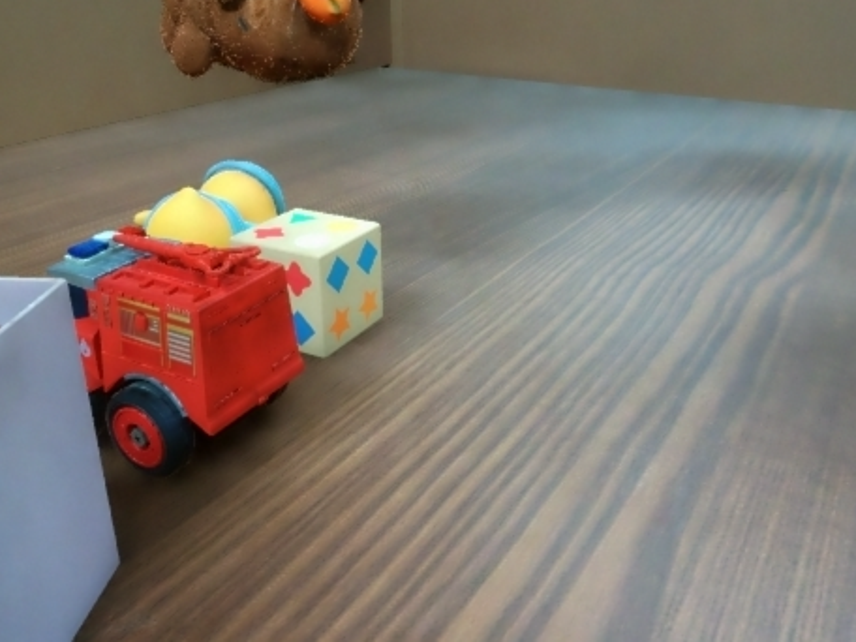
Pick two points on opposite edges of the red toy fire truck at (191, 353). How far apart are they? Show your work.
Real span ≈ 7.2 cm
Edges: (155, 236), (217, 438)
Span in the image = √((217 − 155)² + (438 − 236)²) = 211 px
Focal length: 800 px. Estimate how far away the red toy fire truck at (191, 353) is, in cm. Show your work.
Distance = focal length × real span ÷ span in the image = 800 × 7.2 ÷ 211 = 27.3 cm
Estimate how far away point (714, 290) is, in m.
0.43
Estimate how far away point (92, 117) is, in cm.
77.8
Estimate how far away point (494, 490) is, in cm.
27.3
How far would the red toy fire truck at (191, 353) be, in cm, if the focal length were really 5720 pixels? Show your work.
Distance = focal length × real span ÷ span in the image = 5720 × 7.2 ÷ 211 = 195.2 cm
